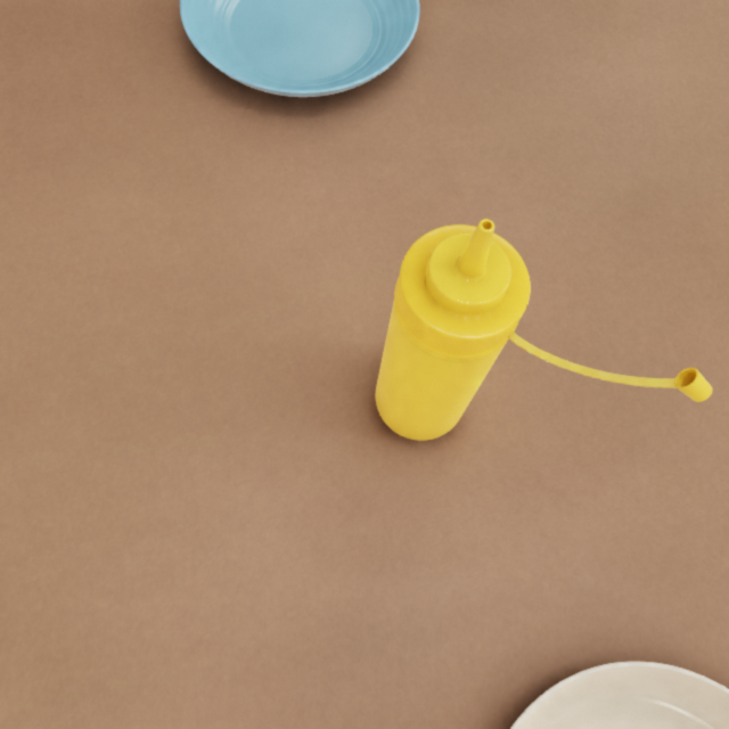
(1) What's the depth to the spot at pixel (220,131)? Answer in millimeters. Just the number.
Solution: 540
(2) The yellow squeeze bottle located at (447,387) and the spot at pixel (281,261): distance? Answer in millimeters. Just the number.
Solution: 199
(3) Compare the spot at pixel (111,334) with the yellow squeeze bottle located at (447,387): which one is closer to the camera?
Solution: yellow squeeze bottle located at (447,387)
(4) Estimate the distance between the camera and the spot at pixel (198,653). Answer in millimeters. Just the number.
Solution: 394
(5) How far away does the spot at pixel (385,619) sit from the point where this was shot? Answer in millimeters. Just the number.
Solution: 407
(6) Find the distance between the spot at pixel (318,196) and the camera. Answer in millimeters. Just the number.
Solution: 521
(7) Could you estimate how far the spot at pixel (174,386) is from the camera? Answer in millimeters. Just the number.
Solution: 456
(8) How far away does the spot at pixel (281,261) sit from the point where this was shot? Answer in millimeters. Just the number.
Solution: 497
